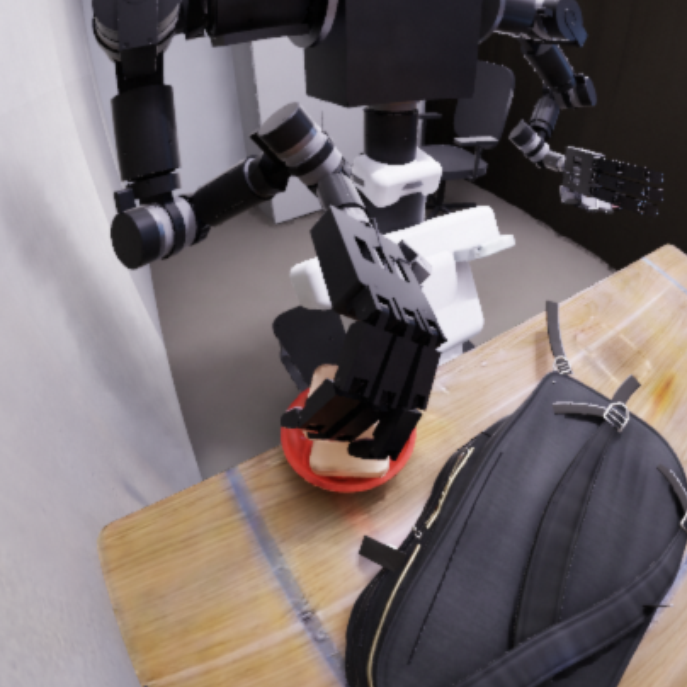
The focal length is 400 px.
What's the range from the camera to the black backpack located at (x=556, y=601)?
0.29m.

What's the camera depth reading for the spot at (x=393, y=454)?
0.37m.

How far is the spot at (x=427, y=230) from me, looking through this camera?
0.84m.

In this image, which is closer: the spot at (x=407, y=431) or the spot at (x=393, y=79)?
The spot at (x=407, y=431).

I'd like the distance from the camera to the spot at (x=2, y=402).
0.34m.

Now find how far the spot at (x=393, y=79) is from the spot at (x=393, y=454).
0.61m.

